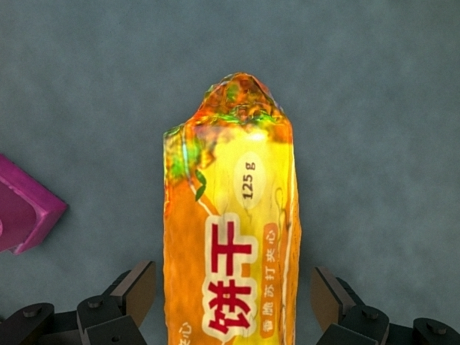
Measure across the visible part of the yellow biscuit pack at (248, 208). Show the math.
Real span ≈ 5.3 cm
Edge pixels: (164, 208), (298, 208)
Span in the image = 298 - 164 = 134 px
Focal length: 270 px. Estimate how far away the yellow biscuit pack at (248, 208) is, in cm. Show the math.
Distance from the camera = focal length * real span / span in the image = 270 * 5.3 / 134 = 10.7 cm
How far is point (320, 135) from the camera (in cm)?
15.6
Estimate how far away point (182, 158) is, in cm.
10.3
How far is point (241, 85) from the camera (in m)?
0.105
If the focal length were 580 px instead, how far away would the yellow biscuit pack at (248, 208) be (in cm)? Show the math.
Distance from the camera = focal length * real span / span in the image = 580 * 5.3 / 134 = 22.9 cm
